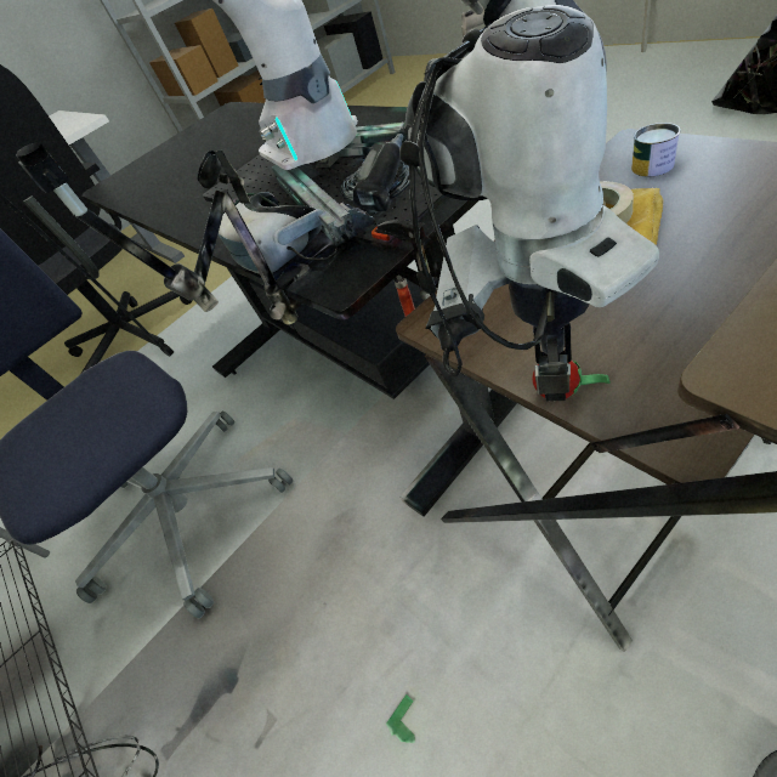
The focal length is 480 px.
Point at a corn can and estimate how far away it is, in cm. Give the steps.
Position in the image: (651, 141)
Edge pixels: (654, 175), (658, 122)
Apparent size = sqrt((658 - 654)^2 + (175 - 122)^2) = 53 px
Real size ≈ 8.7 cm
Depth = focal length * real size / apparent size = 480 * 8.7 / 53 = 78.8 cm
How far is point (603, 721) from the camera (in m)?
0.92
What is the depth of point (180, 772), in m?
1.07
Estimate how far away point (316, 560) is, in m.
1.30
